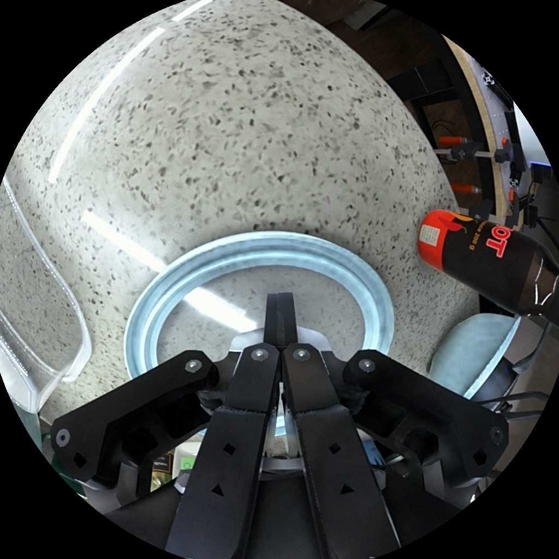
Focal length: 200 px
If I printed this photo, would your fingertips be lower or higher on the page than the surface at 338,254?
lower

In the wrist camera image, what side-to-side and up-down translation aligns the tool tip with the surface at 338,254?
right 3.1cm; up 2.5cm

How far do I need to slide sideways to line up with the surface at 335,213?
right 2.9cm

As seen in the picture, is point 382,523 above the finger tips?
no

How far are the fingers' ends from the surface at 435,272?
about 14.7cm

